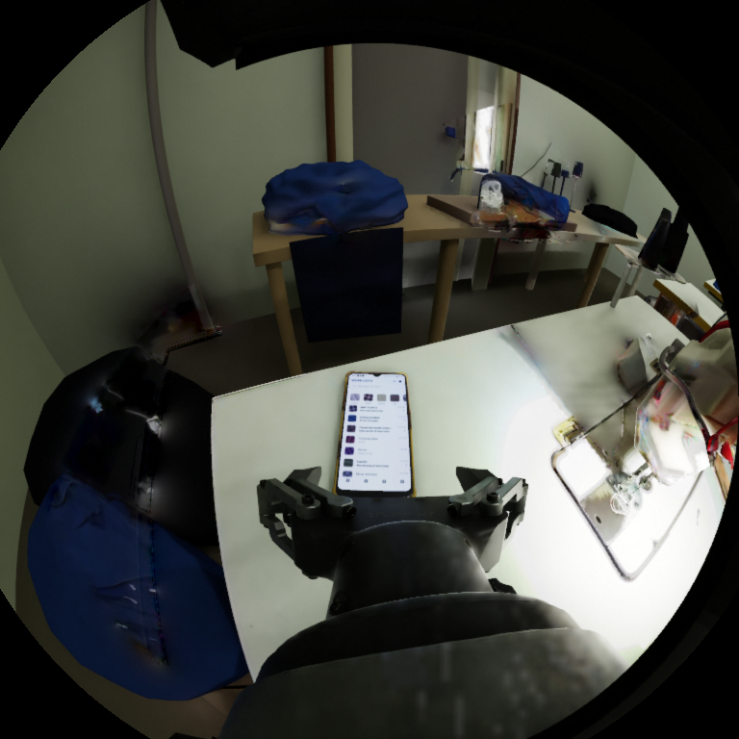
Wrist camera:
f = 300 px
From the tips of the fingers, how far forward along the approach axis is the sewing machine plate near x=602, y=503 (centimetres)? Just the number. 1.2
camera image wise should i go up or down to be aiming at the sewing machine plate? down
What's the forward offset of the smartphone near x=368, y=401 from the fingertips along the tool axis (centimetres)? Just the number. 10.6
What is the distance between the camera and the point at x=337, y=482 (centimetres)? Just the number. 26.2
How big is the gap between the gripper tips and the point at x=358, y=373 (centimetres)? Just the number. 16.0
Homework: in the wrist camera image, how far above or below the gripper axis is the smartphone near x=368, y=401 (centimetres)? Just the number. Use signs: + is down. -4.5
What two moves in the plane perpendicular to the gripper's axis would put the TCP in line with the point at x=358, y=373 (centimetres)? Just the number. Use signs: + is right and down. [-3.1, -7.7]
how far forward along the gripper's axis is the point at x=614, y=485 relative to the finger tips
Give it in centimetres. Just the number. 2.5
